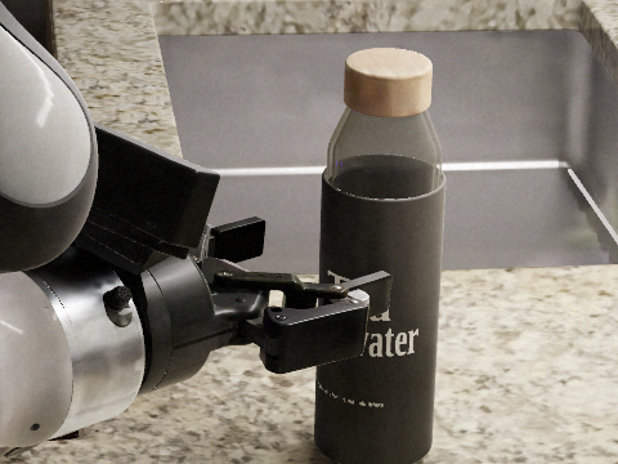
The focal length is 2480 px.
lens-to-point at <367, 219> distance: 1.3m.
greater camera distance (the point at <569, 221>, the point at <433, 282>): The point at <569, 221>.
distance camera to the point at <469, 295>: 1.6m.
the point at <537, 308> camera depth: 1.6m.
the point at <225, 393> depth (from camera): 1.5m.
